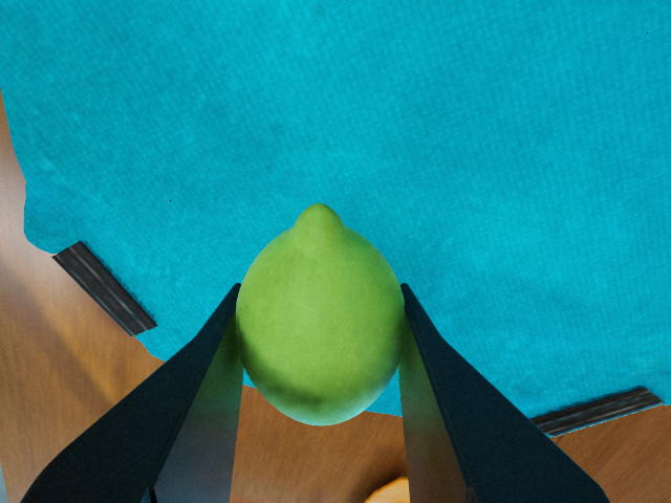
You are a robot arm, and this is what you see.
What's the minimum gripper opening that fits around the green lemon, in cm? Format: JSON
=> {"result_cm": 4.7}
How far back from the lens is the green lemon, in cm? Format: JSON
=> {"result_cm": 11.5}
